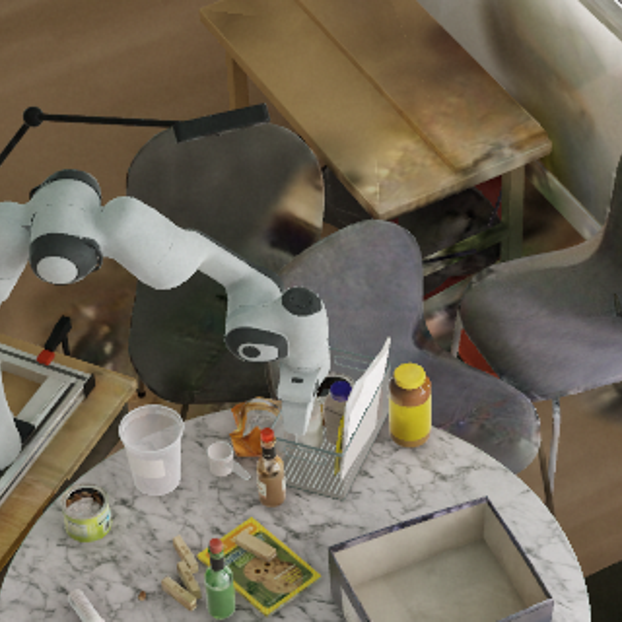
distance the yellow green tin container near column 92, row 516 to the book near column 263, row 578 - 1 ft
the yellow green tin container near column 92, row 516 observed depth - 14 ft
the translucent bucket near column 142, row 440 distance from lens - 15 ft
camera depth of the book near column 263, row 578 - 14 ft
